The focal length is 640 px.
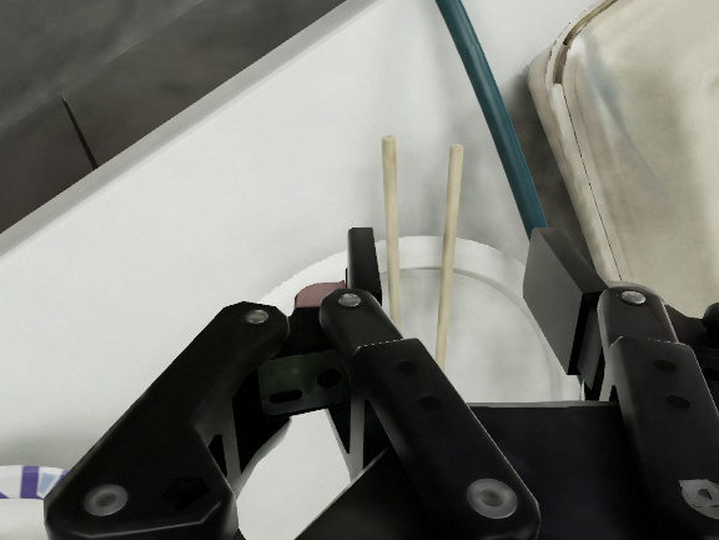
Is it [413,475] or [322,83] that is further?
[322,83]

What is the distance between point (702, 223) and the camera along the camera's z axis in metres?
0.259

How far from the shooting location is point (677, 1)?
241mm

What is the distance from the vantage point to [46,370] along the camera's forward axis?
23.6 centimetres

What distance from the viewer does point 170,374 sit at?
0.104 meters

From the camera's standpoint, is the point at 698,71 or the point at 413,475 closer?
the point at 413,475

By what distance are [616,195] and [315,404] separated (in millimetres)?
187

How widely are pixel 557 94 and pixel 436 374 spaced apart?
177 mm

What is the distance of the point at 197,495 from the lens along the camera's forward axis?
85 millimetres

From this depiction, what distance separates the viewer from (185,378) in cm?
10.3

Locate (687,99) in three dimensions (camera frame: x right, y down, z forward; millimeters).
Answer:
(115, -60, 231)

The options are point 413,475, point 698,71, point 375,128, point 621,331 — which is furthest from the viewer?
point 375,128

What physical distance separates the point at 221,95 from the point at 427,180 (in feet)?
0.315

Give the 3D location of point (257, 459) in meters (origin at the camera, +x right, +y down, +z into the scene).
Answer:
(-0.020, 0.037, 0.122)

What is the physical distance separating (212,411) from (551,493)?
0.051 meters

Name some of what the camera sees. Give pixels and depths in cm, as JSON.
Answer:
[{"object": "wooden stirrer", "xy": [392, 263], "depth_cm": 25.7}]

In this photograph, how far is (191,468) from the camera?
85 millimetres

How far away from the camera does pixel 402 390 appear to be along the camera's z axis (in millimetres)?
94
